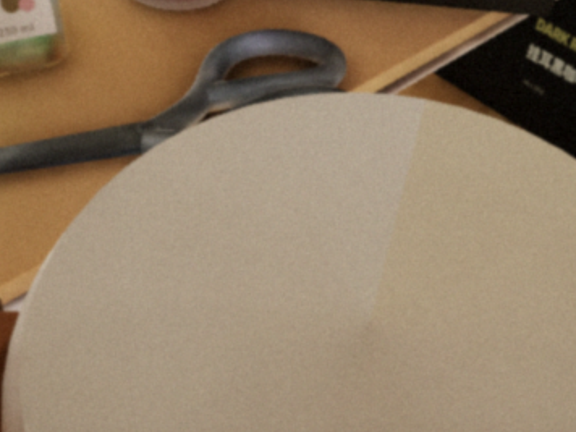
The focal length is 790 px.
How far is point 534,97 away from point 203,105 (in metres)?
0.292

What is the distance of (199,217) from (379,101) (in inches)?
0.78

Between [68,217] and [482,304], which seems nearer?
[482,304]

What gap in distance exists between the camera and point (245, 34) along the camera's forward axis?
0.360m

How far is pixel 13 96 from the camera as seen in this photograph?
0.343 meters

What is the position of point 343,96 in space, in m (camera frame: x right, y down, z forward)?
(0.005, -0.010, 0.069)

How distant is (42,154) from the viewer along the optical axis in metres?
0.313

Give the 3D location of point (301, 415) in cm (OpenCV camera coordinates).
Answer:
(0.1, 1.3, 4.9)

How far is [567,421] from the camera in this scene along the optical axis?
0.049 metres

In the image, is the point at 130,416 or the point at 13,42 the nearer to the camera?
the point at 130,416

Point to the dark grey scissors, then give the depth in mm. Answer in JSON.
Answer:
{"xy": [324, 76], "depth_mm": 345}

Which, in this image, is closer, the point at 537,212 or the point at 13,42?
the point at 537,212

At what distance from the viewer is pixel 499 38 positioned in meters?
0.537

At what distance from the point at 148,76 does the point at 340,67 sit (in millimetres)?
85

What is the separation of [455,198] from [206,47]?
0.323m

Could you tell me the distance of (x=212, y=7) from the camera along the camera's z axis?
39.3cm

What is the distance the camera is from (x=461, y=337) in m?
0.053

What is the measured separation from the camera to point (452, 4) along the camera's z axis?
0.401 meters
